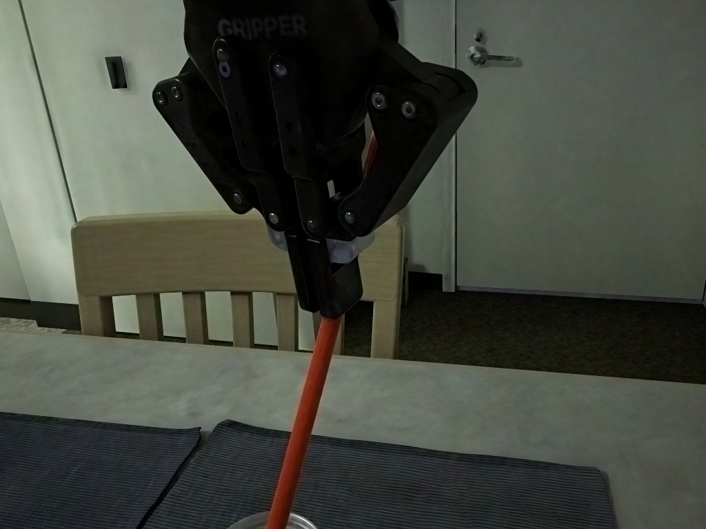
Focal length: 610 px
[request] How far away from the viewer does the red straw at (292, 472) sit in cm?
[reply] Around 25.0 cm.
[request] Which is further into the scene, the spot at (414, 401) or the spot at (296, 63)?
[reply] The spot at (414, 401).
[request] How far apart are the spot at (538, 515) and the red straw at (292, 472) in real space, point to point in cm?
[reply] Around 26.6 cm.
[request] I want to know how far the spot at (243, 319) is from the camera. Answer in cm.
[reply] Around 77.6 cm.
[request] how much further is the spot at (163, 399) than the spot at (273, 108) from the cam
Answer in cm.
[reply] Around 40.4 cm.
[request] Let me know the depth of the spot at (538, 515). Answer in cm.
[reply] Around 43.9 cm.
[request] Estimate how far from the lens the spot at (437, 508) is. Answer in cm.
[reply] Around 45.1 cm.
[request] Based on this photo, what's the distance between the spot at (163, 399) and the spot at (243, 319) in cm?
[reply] Around 18.5 cm.
